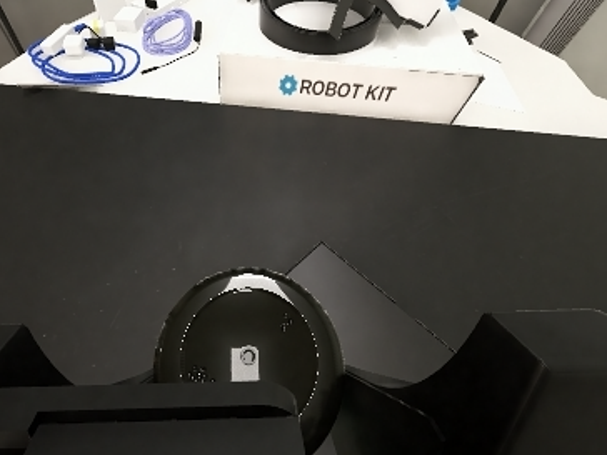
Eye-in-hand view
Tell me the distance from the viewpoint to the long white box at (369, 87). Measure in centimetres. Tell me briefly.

About 57 cm.

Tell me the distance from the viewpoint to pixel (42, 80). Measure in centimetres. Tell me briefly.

About 55 cm.

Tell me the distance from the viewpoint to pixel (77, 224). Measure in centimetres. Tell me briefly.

About 39 cm.

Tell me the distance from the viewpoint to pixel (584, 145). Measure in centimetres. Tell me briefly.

About 63 cm.

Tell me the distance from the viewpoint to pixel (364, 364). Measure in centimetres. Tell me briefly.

About 30 cm.

